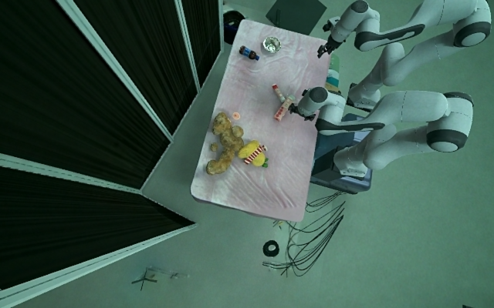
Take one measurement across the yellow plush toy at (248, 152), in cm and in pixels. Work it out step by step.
True size ≈ 15.2 cm
Edges: (238, 151), (263, 154)
Size in the image = √((263 − 238)² + (154 − 151)²) = 25 px
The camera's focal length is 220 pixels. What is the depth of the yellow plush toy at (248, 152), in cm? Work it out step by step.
Distance = focal length × true size / size in the image = 220 × 15.2 / 25 = 133.8 cm
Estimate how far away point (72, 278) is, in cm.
36.1
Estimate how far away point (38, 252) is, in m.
0.38
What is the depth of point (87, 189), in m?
1.07
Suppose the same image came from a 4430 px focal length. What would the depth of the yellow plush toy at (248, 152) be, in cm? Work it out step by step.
Distance = focal length × true size / size in the image = 4430 × 15.2 / 25 = 2693.4 cm
